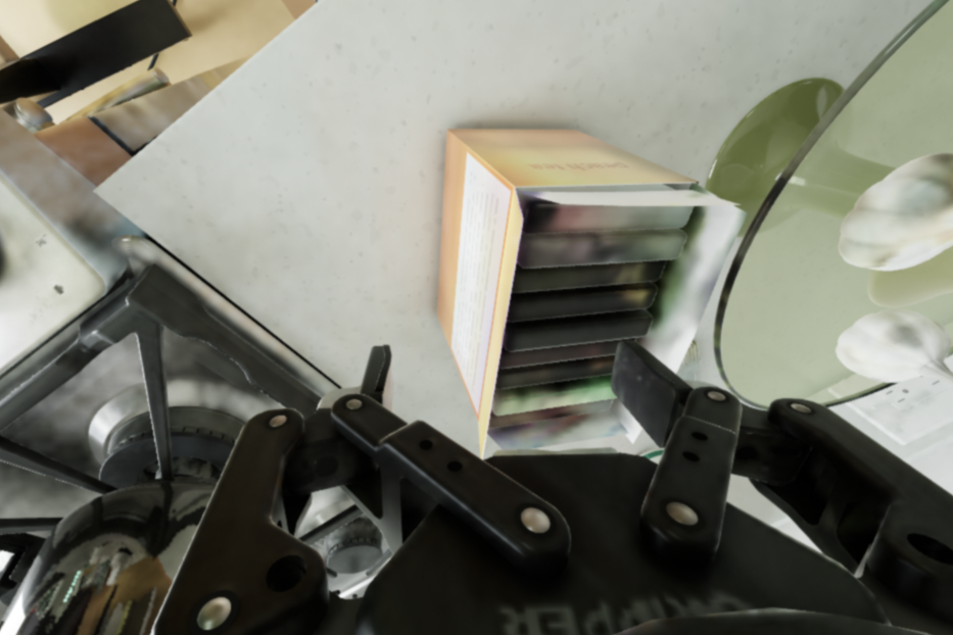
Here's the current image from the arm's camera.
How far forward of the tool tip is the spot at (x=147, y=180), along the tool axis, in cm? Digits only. 8.9
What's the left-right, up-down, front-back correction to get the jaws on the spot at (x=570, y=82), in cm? 5.9 to the right, 11.9 up and 12.0 forward
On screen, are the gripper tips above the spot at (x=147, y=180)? no
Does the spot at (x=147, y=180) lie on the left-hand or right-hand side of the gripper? left
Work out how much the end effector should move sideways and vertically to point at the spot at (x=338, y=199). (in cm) 8.2 to the left and 5.3 up
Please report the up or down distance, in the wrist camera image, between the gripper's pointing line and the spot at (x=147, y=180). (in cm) 6.5 up
